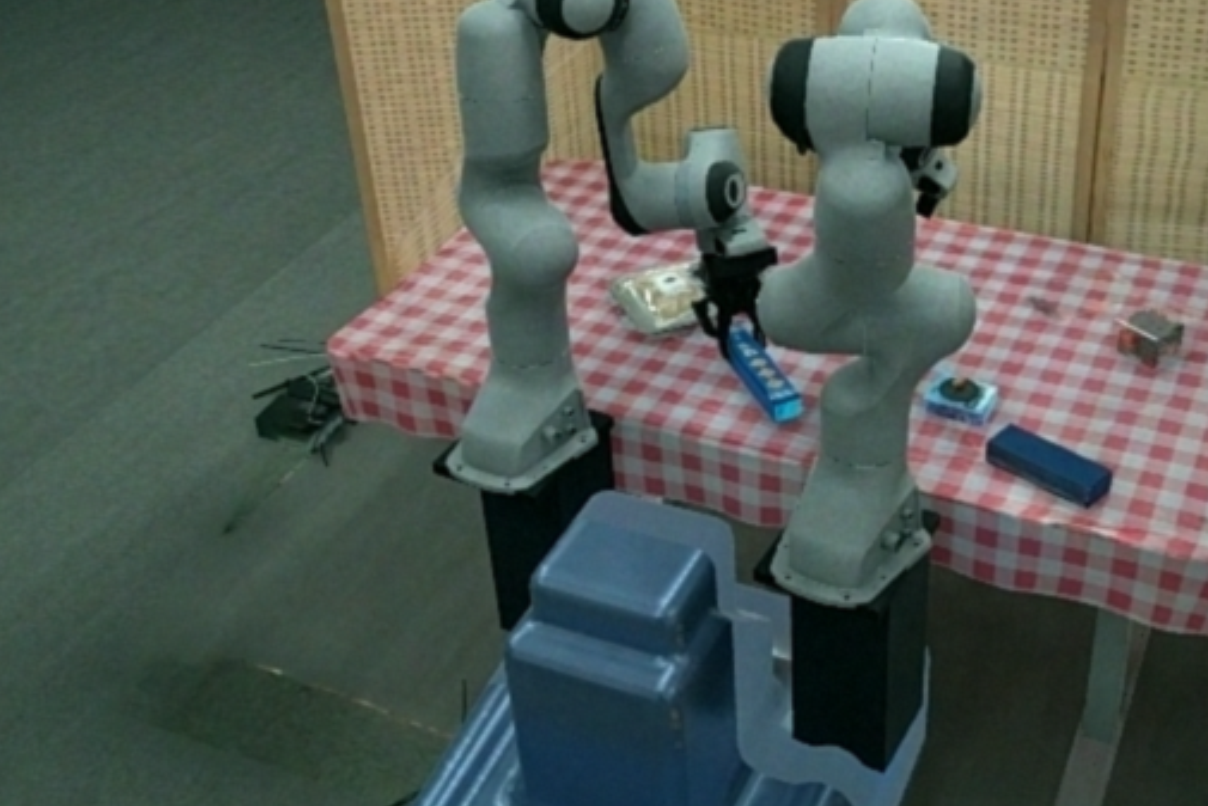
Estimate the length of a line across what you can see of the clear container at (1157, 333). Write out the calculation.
Real size ~ 14.6 cm
Opposite edges: (1114, 353), (1205, 313)
Apparent size = sqrt((1205 - 1114)**2 + (353 - 313)**2) = 99 px
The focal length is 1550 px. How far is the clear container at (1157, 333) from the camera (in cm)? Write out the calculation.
Distance from the camera = focal length * real size / apparent size = 1550 * 14.6 / 99 = 228.6 cm
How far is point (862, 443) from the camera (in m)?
1.869
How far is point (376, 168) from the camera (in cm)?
333.5
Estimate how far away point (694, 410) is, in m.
2.251
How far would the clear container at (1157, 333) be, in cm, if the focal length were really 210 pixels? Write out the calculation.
Distance from the camera = focal length * real size / apparent size = 210 * 14.6 / 99 = 31.0 cm
